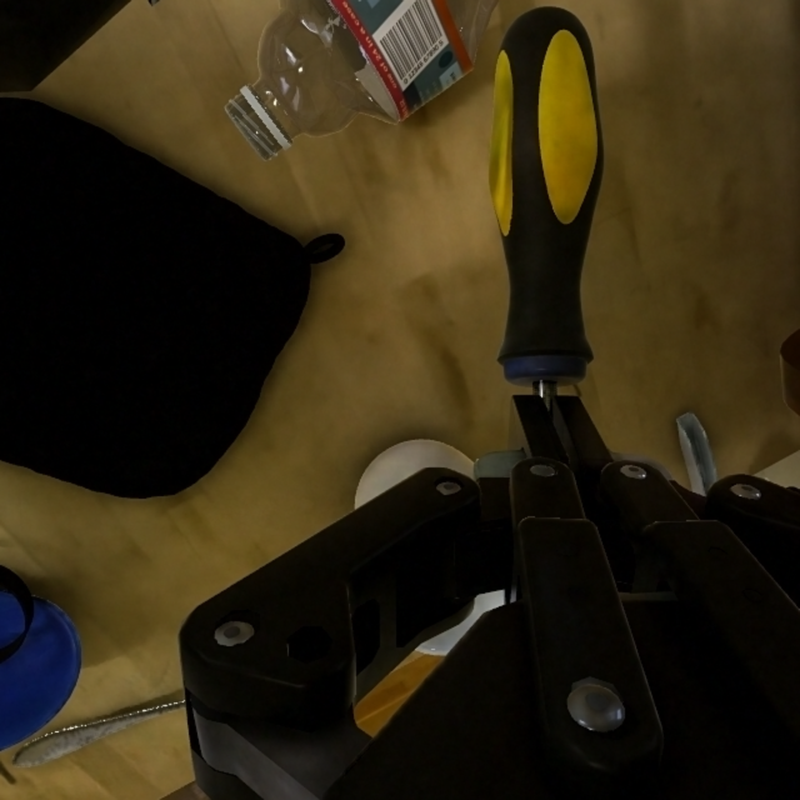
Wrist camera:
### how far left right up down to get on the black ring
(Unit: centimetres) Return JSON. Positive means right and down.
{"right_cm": -22.4, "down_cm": 14.8}

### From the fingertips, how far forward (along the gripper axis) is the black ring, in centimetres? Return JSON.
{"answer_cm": 10.6}

